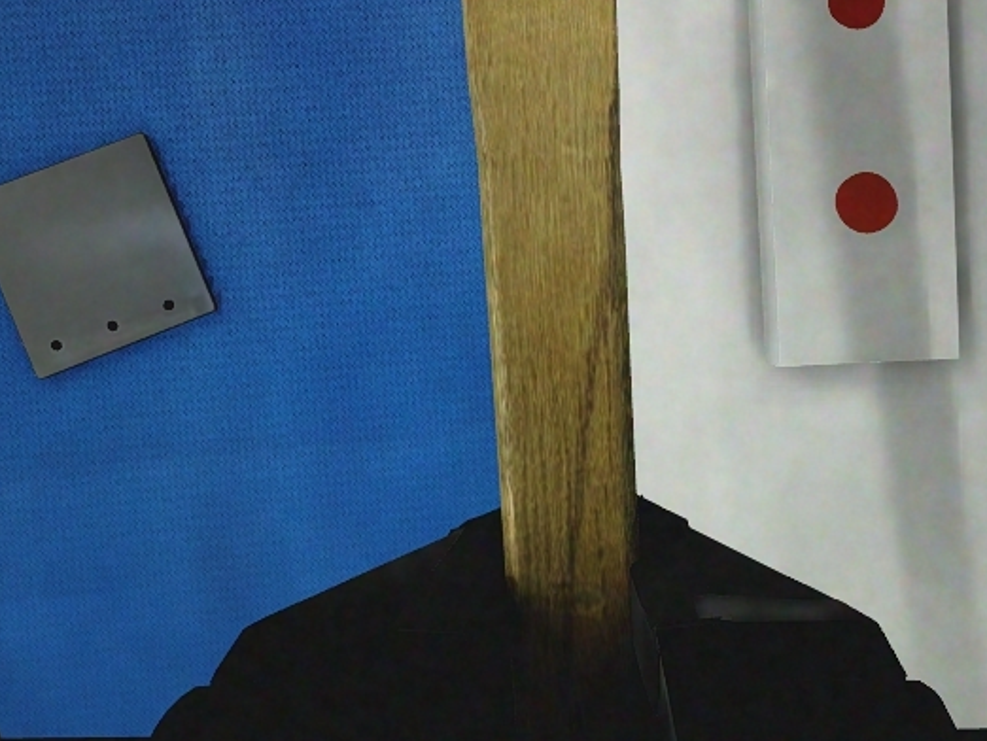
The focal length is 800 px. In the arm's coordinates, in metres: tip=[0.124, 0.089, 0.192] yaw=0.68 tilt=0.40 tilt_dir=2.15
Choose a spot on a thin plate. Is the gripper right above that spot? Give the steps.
Thin plate: at (110, 258)
Where the gripper would land: (567, 433)
Gap right in the image ≈ -0.150 m
Gap up in the image ≈ 0.058 m
Image right, in the arm's axes = (cos(yaw), sin(yaw)) = (cos(0.68), sin(0.68)) = (0.778, 0.629)
Image up, in the arm's axes = (-sin(yaw), cos(yaw)) = (-0.629, 0.778)
Move = gap right × image right + gap up × image up = -0.150 × (0.778, 0.629) + 0.058 × (-0.629, 0.778) = (-0.153, -0.049) m
New position = tip + move = (0.124, 0.089) + (-0.153, -0.049) = (-0.029, 0.040) m
Distance to move = √((-0.153)² + (-0.049)²) = 0.161 m
Lined up (within 0.02 m)? 0.161 ≥ 0.02, so no
